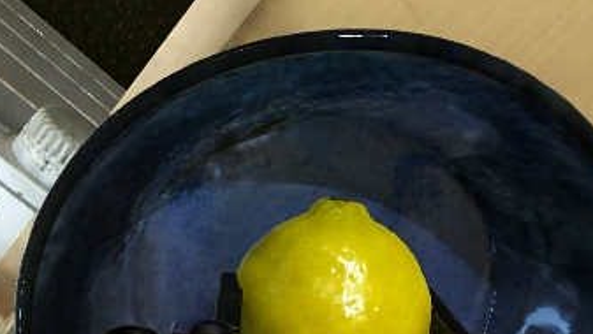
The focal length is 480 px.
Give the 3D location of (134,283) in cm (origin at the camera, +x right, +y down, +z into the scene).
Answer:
(-6.3, 4.5, 17.2)

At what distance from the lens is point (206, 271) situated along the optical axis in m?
0.185

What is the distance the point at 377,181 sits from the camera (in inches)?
7.24

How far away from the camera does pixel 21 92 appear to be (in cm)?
40.2

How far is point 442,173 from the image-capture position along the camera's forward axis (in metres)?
0.181

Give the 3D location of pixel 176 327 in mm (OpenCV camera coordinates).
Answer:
(-33, 44, 122)

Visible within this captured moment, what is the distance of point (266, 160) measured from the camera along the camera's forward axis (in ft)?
0.576

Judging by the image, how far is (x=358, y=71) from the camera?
13.8 cm

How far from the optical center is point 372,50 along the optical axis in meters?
0.120

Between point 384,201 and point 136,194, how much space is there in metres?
0.093

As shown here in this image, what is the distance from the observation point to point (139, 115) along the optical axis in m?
0.117

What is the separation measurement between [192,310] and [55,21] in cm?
79.6

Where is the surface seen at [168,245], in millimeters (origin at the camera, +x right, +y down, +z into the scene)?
(-51, 31, 176)

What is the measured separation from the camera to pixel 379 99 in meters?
0.154
